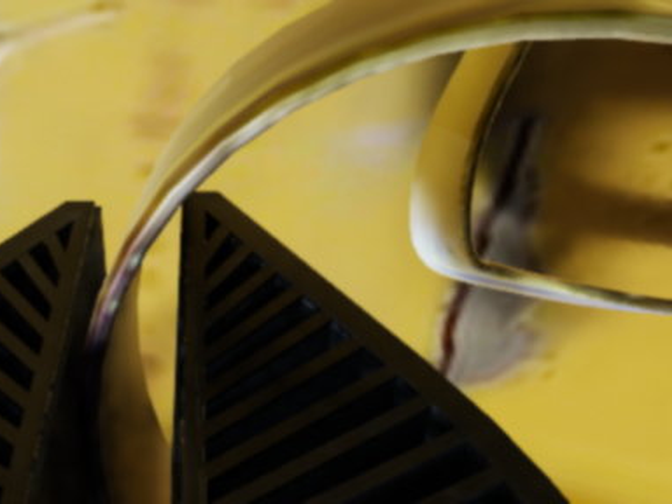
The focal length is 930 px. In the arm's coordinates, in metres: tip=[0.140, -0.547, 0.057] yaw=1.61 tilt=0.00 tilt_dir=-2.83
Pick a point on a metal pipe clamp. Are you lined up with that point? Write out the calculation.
Metal pipe clamp: at (461, 133)
Spot straight below the gripper: (174, 58)
Gap right in the image: about 0.038 m
Gap up in the image: about -0.001 m
Image right, in the arm's axes = (cos(yaw), sin(yaw)) = (cos(1.61), sin(1.61)) = (-0.039, 0.999)
Image up, in the arm's axes = (-sin(yaw), cos(yaw)) = (-0.999, -0.039)
Move = gap right * image right + gap up * image up = 0.038 * (-0.039, 0.999) + (-0.001) * (-0.999, -0.039) = (0.000, 0.038) m
Goal = tip + move = (0.140, -0.547) + (0.000, 0.038) = (0.140, -0.509) m
Length of the move = sqrt(0.000^2 + 0.038^2) = 0.038 m
Lined up (within 0.02 m)? 0.038 >= 0.02, so no
